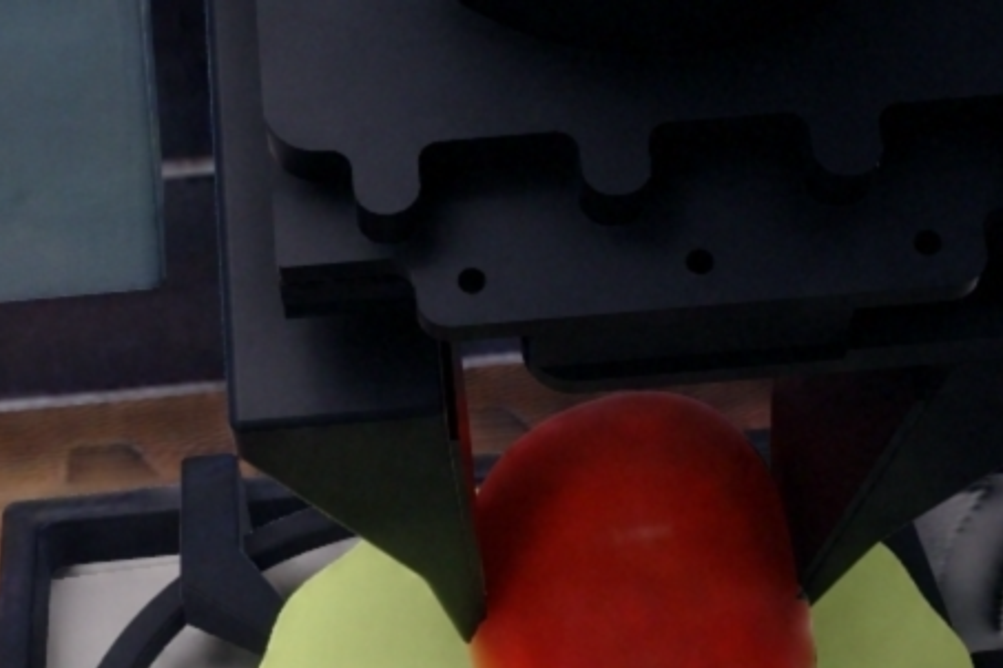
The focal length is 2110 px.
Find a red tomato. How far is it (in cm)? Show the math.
Position in the image: (607, 516)
Endpoints: (467, 647), (792, 557)
Size in the image = √((792 − 467)² + (647 − 557)²) = 337 px
Real size ≈ 4.2 cm
Distance = focal length × real size / size in the image = 2110 × 4.2 / 337 = 26.3 cm
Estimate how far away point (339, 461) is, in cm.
21.0
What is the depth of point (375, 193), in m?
0.182
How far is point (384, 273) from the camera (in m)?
0.188
